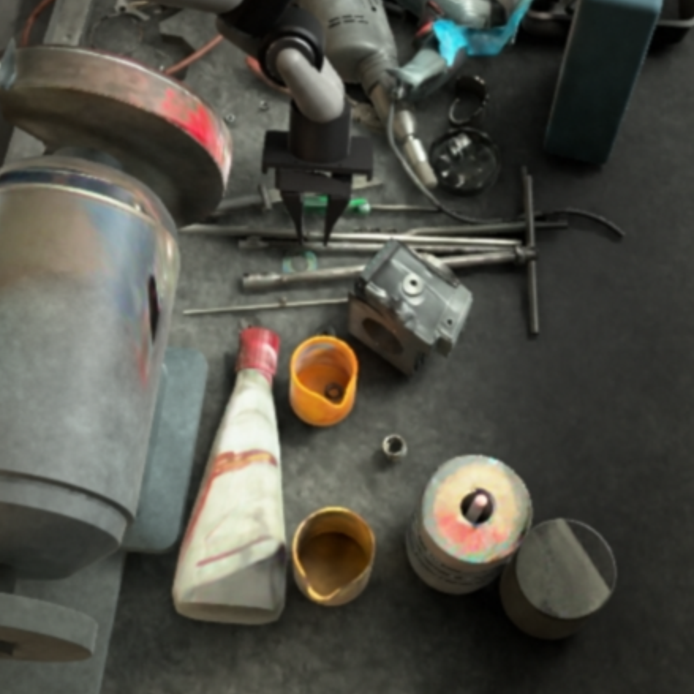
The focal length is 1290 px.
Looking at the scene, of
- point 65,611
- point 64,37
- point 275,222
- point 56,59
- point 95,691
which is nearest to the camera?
point 65,611

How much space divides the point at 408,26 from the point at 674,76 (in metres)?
0.29

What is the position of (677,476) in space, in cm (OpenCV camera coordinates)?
(31.4, 12.3, 120.6)

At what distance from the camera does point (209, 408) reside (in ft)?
3.98

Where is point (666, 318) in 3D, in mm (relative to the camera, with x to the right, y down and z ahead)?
(319, -29, 1271)

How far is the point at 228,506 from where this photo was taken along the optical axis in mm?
1117

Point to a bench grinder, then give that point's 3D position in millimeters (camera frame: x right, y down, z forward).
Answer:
(11, 509), at (-229, 111, 893)

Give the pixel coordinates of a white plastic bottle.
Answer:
(217, 571)

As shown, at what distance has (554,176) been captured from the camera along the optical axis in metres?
1.33

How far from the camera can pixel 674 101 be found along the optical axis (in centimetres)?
137.3

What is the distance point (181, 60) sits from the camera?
1406mm

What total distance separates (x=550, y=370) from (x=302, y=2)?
1.540ft

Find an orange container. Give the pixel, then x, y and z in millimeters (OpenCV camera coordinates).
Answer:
(316,359), at (-28, 12, 1212)

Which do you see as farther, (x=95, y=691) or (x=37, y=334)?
(x=95, y=691)

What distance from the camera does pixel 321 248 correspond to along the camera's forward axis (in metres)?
1.28

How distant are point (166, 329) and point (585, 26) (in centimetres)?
46.4

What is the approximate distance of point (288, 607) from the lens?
3.757 feet

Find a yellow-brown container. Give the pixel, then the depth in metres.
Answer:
(320,574), 1.153 metres

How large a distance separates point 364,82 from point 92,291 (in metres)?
0.48

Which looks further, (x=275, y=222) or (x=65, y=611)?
(x=275, y=222)

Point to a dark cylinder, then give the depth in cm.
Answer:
(568,555), 108.1 cm

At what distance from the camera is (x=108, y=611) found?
3.655 feet
